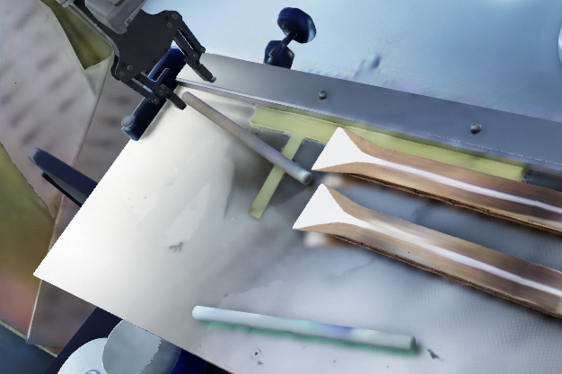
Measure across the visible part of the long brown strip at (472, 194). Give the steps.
Actual size ≈ 3.3 cm
Endpoints: (469, 208), (479, 171)
Size in pixels = √((479 - 469)² + (208 - 171)²) = 38 px
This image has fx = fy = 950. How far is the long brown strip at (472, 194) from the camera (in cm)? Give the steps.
Depth = focal length × actual size / size in pixels = 950 × 3.3 / 38 = 82.5 cm
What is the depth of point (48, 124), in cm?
171.1
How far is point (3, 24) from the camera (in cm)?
161.0
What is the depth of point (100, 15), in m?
0.82
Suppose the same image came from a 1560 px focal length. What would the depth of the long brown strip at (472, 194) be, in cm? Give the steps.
Depth = focal length × actual size / size in pixels = 1560 × 3.3 / 38 = 135.5 cm
